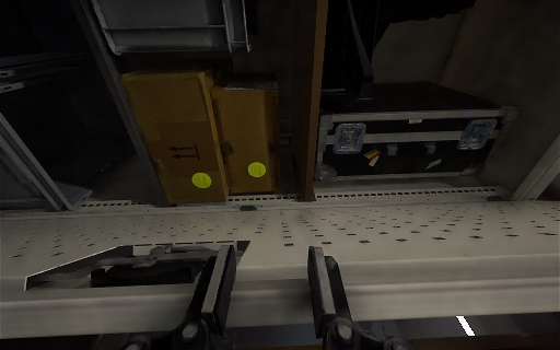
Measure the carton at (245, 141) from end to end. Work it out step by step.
True size ≈ 42.7 cm
Edge pixels: (243, 73), (248, 192)
Size in the image = √((248 − 243)² + (192 − 73)²) = 119 px
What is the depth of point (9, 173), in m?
0.664
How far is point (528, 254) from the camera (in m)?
0.159
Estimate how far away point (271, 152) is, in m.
0.708
